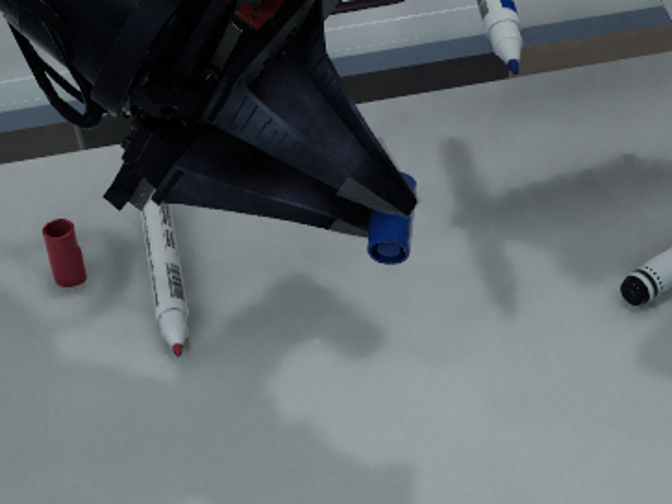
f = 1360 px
range to the red marker near column 160, row 238 (centimeters) = 64.2
nearest pick (the spot at pixel column 165, row 65, the spot at pixel column 160, row 375) = spot at pixel column 165, row 65
depth to the spot at pixel column 82, row 221 (centimeters) = 67.9
nearest to cam (the spot at pixel column 84, row 249|the spot at pixel column 13, row 63) = spot at pixel column 84, row 249
range the spot at pixel column 652, row 488 to the red marker near column 160, row 238 (centimeters) = 25.1
greater camera distance (the spot at pixel column 615, row 139, the spot at pixel column 652, row 488) = spot at pixel column 615, row 139
Euclidean the spot at pixel column 165, row 65–the spot at pixel column 615, row 139 (centimeters) = 31.3
